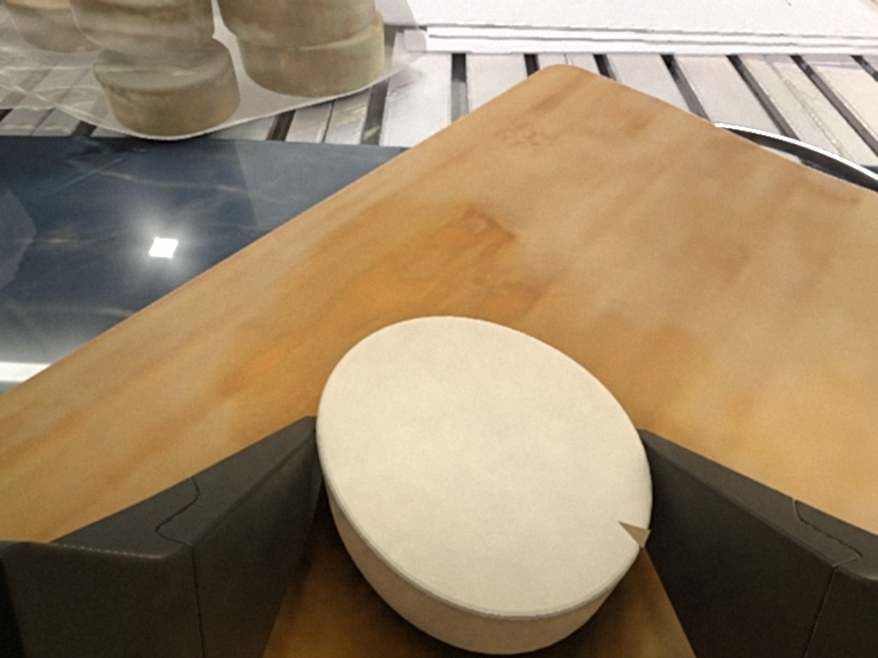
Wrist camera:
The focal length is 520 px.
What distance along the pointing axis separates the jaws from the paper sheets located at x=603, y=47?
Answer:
Estimated 23.1 cm.
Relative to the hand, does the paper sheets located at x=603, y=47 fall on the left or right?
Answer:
Right!
